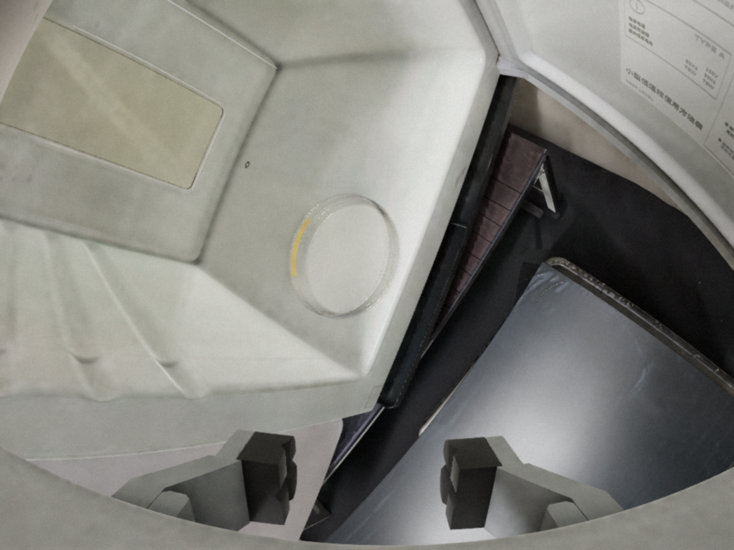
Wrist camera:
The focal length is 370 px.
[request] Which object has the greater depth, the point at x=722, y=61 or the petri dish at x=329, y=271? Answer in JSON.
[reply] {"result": "petri dish at x=329, y=271"}
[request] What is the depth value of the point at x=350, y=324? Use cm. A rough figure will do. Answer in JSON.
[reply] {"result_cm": 27}
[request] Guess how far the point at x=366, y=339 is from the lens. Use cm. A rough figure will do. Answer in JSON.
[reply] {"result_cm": 26}
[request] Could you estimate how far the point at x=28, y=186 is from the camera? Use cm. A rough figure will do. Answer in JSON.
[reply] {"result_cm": 22}
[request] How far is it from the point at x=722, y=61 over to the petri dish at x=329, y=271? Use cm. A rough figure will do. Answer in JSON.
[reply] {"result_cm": 26}
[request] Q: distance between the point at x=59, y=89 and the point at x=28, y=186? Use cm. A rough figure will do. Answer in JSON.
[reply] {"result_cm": 9}
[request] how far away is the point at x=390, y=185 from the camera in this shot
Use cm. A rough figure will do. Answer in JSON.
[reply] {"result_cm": 27}
